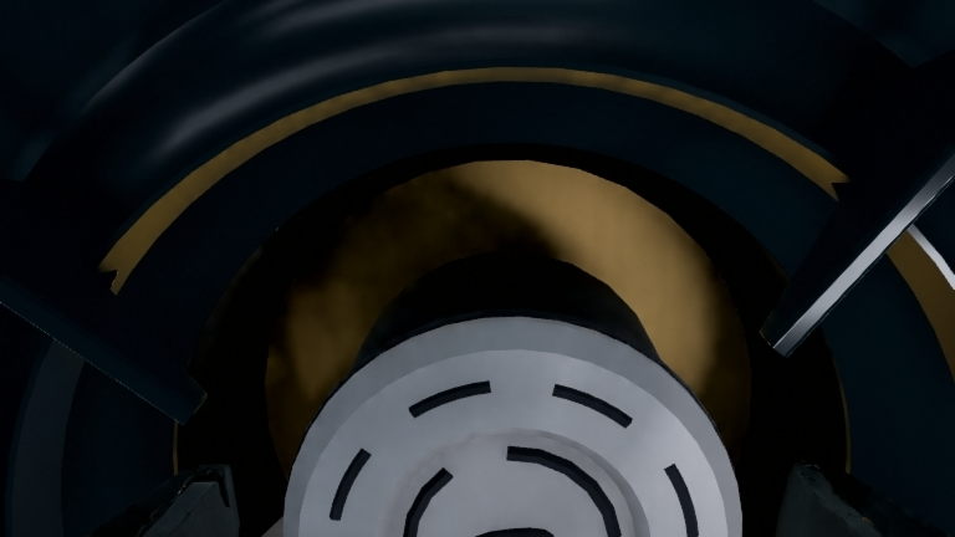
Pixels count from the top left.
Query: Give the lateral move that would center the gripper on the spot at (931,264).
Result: Right by 5.4 cm
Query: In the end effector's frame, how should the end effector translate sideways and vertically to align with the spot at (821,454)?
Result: Right by 6.0 cm and down by 4.0 cm
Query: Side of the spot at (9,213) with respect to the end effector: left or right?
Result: Left
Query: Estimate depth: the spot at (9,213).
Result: 11.2 cm
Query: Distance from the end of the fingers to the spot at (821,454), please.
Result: 9.1 cm
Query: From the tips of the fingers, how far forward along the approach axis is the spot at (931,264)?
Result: 2.6 cm
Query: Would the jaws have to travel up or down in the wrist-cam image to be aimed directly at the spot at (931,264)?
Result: Up
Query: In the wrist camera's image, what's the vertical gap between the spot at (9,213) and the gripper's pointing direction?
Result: Up by 2.2 cm
